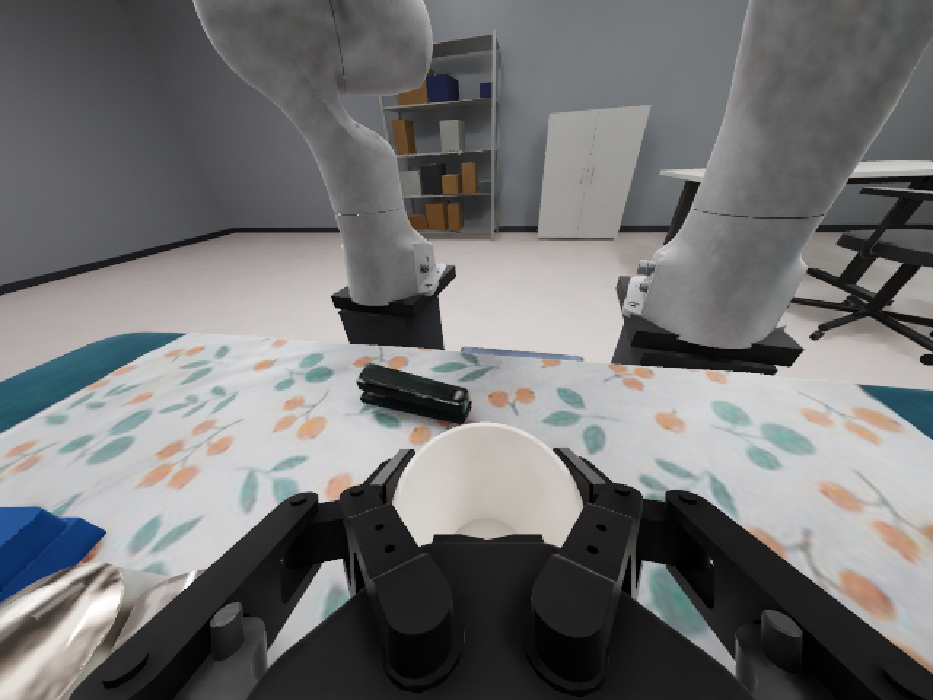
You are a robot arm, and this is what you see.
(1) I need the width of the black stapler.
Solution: 4.2 cm
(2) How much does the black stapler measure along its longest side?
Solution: 12.0 cm
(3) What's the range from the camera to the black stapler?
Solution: 27.0 cm
